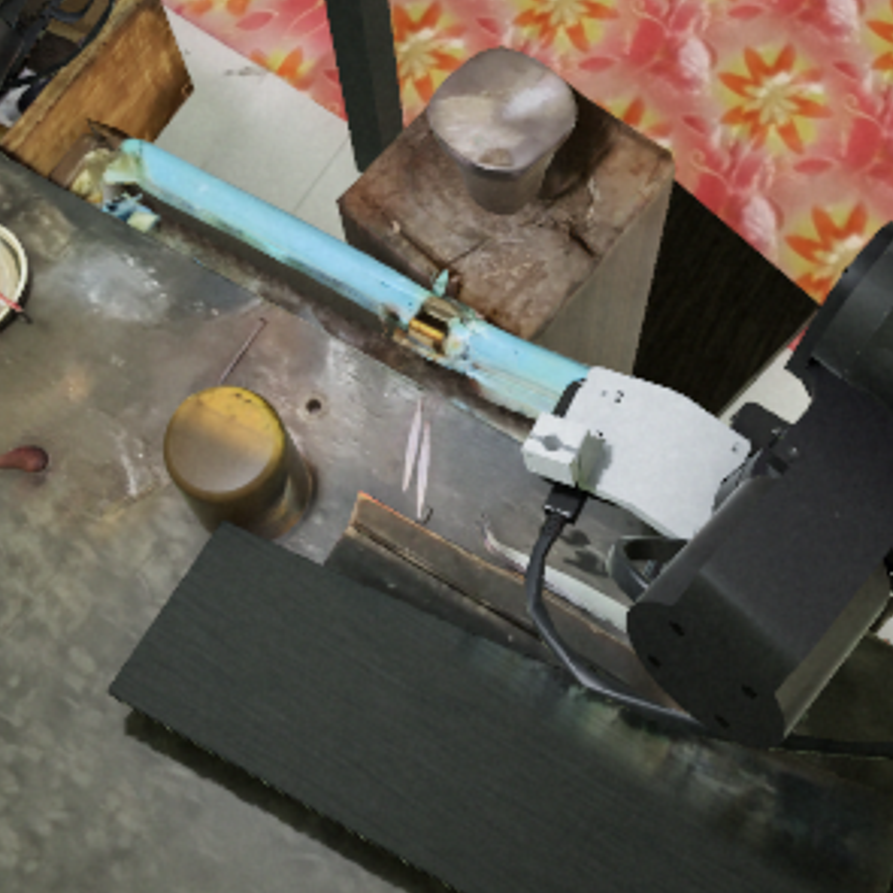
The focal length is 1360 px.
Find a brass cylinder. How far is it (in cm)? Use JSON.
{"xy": [249, 455], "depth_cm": 60.9}
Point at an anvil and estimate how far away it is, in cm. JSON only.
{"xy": [516, 116], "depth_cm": 73.8}
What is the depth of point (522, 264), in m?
0.79
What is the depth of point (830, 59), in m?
1.58
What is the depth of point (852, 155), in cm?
152.0
